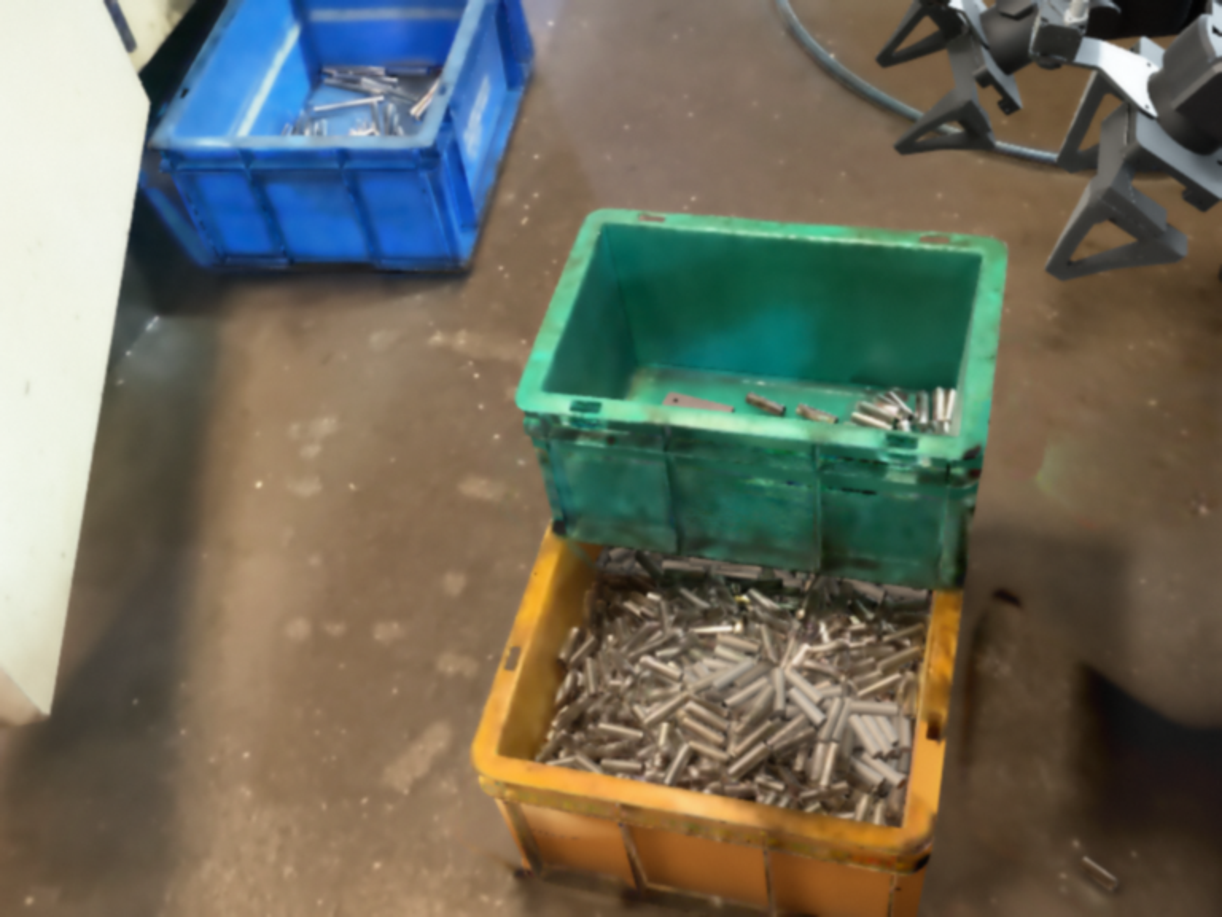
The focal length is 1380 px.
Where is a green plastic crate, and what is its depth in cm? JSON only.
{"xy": [710, 476], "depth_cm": 95.5}
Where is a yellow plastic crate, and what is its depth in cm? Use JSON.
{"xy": [742, 862], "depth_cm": 95.7}
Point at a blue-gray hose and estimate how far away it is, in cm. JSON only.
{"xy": [817, 51], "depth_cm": 165.3}
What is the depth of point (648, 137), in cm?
162.5
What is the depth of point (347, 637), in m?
1.220
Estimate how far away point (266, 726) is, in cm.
117.2
